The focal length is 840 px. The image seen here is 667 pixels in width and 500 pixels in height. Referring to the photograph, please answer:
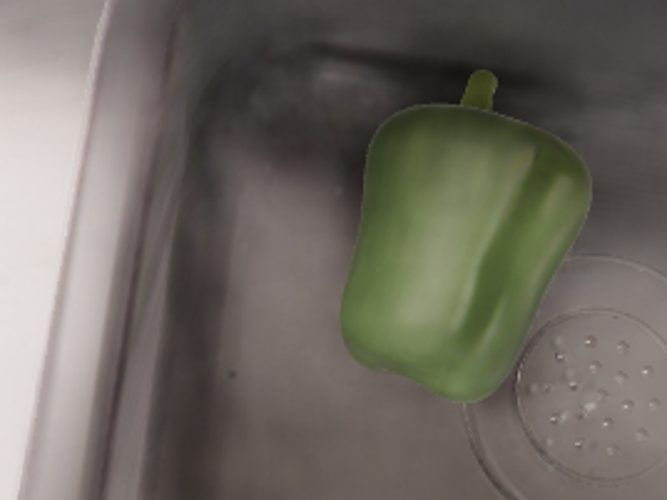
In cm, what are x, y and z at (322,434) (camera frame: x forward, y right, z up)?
(19.9, -0.4, -4.2)

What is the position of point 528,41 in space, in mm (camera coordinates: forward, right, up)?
(199, 43, 48)

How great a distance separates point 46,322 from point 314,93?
0.100m

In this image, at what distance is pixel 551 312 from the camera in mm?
213

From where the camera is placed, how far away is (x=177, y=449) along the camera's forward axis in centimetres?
19.0

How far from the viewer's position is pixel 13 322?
0.133 meters

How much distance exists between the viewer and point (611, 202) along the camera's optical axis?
21.9 centimetres

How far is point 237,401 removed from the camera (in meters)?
0.196

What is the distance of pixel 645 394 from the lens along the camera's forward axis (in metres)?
0.216

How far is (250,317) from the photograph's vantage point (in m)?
0.198

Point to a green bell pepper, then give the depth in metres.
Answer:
(503, 190), 0.165 metres

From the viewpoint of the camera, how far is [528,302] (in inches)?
6.87
